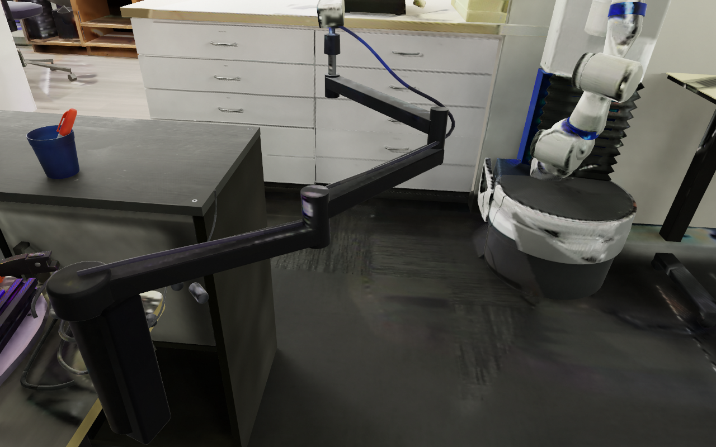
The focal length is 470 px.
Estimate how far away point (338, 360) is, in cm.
150.8
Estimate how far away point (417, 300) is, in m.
1.77
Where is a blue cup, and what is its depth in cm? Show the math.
Pixel: (53, 163)
Edge pixels: (48, 125), (58, 179)
Apparent span = √((58 - 48)² + (179 - 125)²) = 55 px
True span ≈ 10.4 cm
Distance = focal length · true span / apparent span = 470 · 10.4 / 55 = 88.9 cm
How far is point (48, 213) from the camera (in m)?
0.84
